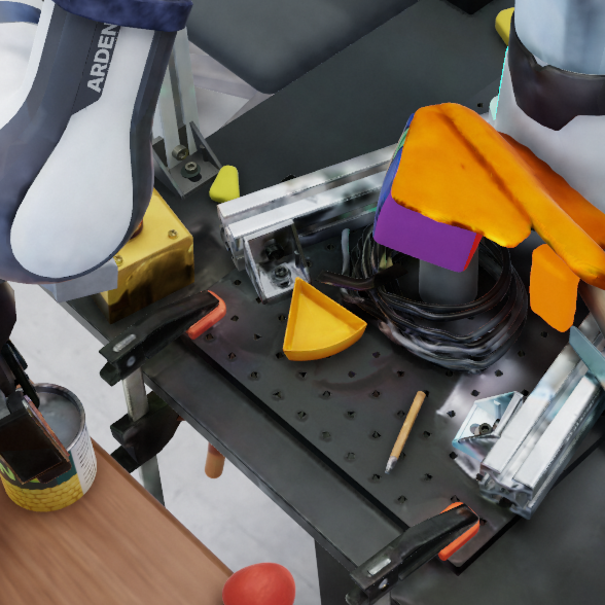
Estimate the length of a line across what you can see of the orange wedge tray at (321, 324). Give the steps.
Physical size ≈ 5.6 cm
Edges: (292, 359), (333, 300)
Size in the image = √((333 - 292)² + (359 - 300)²) = 72 px
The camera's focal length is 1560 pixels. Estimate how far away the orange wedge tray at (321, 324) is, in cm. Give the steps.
Depth = focal length × physical size / size in the image = 1560 × 5.6 / 72 = 121.3 cm
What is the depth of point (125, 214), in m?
0.75
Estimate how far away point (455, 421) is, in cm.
111.0
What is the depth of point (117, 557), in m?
1.01
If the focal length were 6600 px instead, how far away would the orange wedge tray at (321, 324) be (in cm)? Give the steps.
Depth = focal length × physical size / size in the image = 6600 × 5.6 / 72 = 513.3 cm
